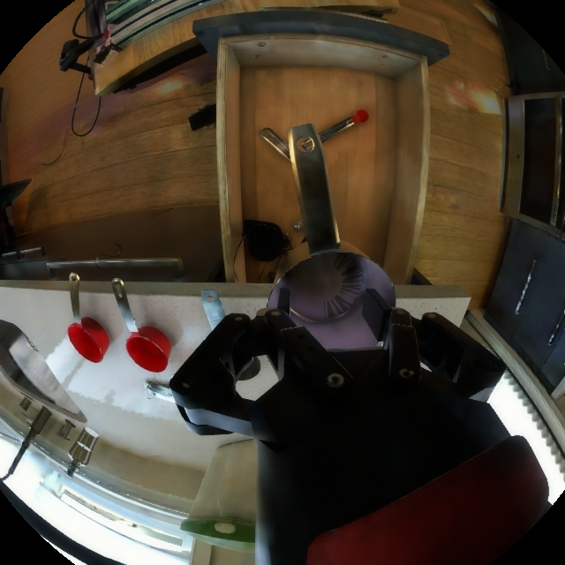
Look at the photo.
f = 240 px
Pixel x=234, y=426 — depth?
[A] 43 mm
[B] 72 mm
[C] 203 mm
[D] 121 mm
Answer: [B]
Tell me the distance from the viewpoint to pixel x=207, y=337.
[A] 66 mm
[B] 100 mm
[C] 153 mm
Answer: [B]
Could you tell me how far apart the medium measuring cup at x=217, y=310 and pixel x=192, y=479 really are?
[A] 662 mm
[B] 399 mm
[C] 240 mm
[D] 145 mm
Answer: [A]
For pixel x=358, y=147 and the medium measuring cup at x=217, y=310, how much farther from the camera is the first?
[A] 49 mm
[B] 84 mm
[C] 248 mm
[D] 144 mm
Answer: [B]
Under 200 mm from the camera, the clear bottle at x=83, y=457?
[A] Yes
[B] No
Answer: [B]
